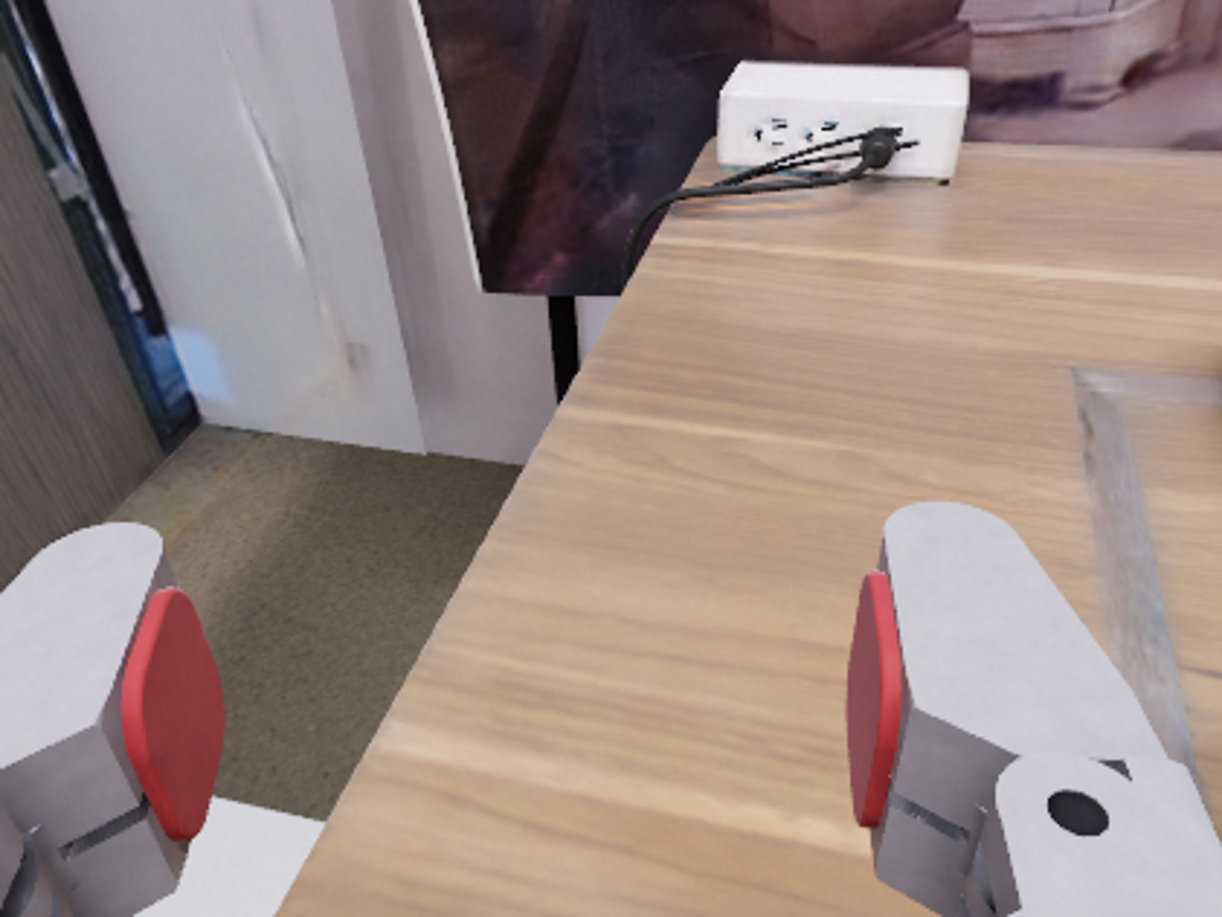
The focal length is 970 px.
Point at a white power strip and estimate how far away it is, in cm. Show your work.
Position in the image: (814, 114)
Opposite edges: (720, 118), (963, 127)
Apparent span = sqrt((963 - 720)^2 + (127 - 118)^2) = 243 px
Physical span ≈ 13.8 cm
Depth = focal length * physical span / apparent span = 970 * 13.8 / 243 = 55.1 cm
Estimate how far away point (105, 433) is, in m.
1.727
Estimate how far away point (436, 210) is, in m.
1.542
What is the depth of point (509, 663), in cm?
30.7
